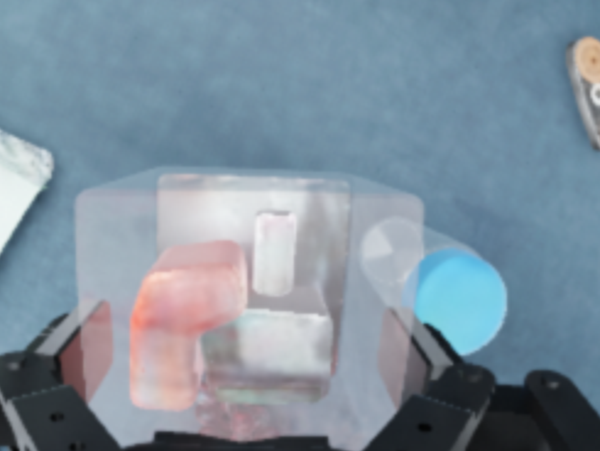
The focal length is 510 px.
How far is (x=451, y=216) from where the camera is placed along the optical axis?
35.1cm

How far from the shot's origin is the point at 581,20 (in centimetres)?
33.7

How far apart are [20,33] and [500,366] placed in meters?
0.443

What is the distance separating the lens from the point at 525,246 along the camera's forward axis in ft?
1.184

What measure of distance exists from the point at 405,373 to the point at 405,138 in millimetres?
239

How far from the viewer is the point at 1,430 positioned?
91 millimetres

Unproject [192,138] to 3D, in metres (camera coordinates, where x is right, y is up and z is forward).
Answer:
(-0.071, 0.057, 0.325)

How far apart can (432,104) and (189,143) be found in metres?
0.168

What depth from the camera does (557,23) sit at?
33.5 cm

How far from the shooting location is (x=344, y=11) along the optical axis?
0.320 m

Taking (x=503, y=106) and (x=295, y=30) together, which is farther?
(x=503, y=106)

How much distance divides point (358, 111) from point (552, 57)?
0.163m

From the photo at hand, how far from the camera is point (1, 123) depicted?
309 mm

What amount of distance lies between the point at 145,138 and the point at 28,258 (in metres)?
0.125

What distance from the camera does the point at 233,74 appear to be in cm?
32.0

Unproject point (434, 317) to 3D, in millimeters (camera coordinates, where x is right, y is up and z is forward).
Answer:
(61, -41, 219)

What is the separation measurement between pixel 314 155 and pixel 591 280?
0.255m

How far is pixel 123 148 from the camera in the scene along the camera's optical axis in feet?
1.054

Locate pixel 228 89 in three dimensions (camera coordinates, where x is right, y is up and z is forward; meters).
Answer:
(-0.046, 0.090, 0.322)
